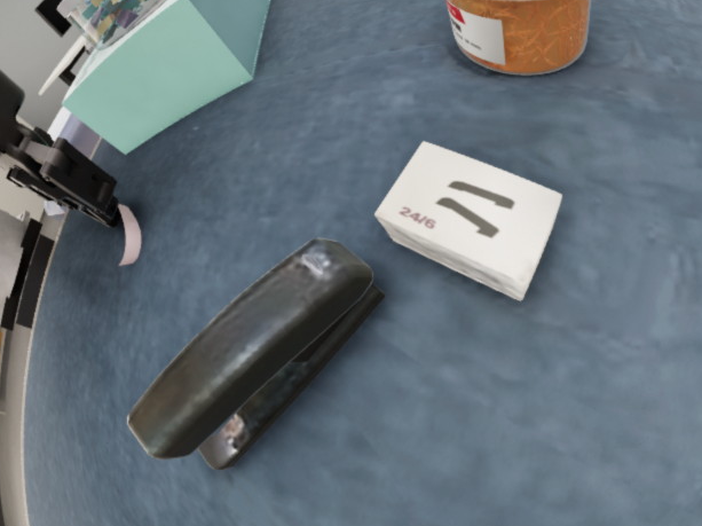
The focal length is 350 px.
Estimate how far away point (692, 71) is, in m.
0.138
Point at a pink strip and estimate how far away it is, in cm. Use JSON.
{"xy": [129, 226], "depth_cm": 21.7}
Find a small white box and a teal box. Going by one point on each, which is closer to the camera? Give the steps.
Small white box: at (486, 227), depth ≈ 11.4 cm
Teal box: at (109, 96), depth ≈ 22.5 cm
Comparison: 11.4 < 22.5
Closer to the camera: small white box
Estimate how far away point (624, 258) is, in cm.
11.7
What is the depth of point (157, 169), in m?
0.248
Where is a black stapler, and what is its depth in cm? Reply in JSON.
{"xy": [320, 301], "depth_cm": 11.0}
